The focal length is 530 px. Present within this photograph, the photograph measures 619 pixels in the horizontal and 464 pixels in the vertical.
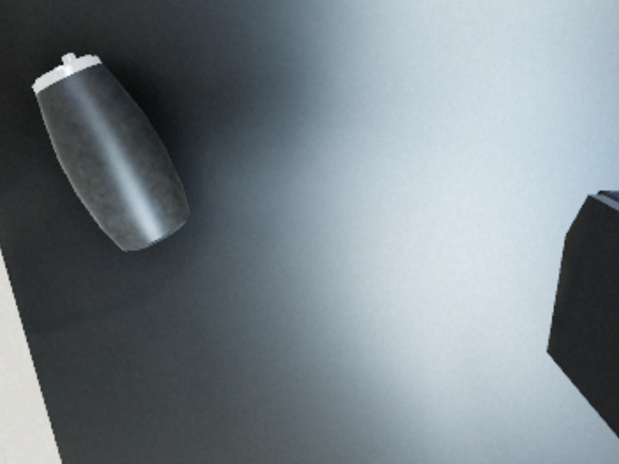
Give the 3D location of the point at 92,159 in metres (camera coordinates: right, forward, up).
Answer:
(-0.054, 0.127, 0.018)

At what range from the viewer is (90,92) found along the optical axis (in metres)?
0.12

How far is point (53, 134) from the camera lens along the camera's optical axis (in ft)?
0.42

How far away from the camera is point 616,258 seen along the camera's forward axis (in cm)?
6.6

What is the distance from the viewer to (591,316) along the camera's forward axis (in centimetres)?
7.0

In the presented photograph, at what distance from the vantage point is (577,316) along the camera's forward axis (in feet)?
0.24

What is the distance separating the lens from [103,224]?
0.14 m

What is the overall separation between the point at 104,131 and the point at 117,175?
1.1 cm

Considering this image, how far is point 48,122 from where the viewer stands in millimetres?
128

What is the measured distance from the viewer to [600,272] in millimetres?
69

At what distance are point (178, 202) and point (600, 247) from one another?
102 millimetres

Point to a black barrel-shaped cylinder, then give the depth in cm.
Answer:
[133, 182], 13.1 cm

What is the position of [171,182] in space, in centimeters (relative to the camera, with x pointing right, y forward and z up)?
(-3.7, 13.9, 1.3)
